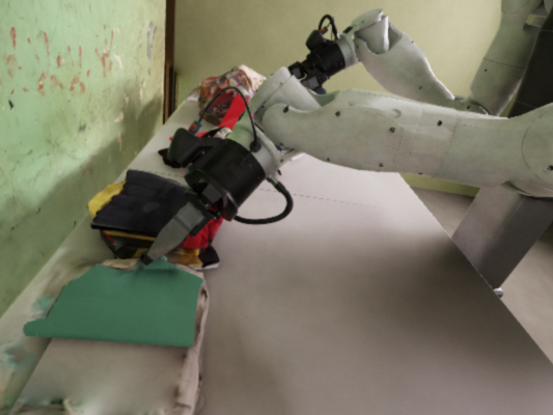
Given 15 centimeters, is the spot at pixel [106, 352] nearer the camera than that? Yes or no?
No
Depth to the folded teal garment at [143, 306], please.
33.8 centimeters
Depth reading at the spot at pixel [107, 398]?
28.2 centimeters
